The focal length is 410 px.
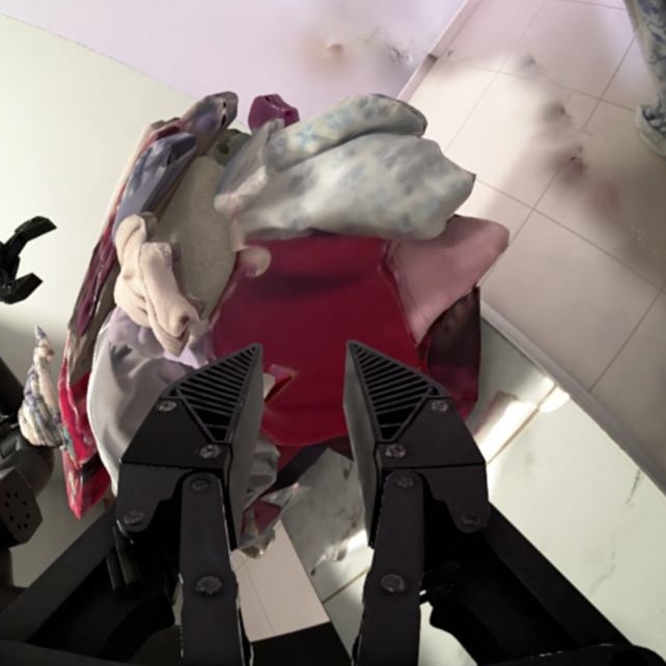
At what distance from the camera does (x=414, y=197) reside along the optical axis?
29.0cm

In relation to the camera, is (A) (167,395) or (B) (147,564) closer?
(B) (147,564)

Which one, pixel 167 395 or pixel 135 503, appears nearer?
pixel 135 503

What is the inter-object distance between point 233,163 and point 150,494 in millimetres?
341

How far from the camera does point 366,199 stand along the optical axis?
0.957 ft

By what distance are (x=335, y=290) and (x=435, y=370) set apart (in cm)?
11.3

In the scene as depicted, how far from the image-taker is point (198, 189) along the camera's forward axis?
32.7cm

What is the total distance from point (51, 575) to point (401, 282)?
0.943 ft

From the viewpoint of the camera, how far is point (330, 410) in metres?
0.312

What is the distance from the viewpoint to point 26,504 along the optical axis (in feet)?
1.330

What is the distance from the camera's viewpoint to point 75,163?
5.070 ft

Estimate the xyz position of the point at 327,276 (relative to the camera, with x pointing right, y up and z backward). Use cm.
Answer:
(-0.4, 4.0, -29.0)

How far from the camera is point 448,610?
6.1 cm

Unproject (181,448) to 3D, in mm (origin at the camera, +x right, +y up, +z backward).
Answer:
(-34, -26, -86)

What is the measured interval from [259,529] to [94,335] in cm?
25.8

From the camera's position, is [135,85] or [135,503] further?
[135,85]

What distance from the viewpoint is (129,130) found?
62.50 inches
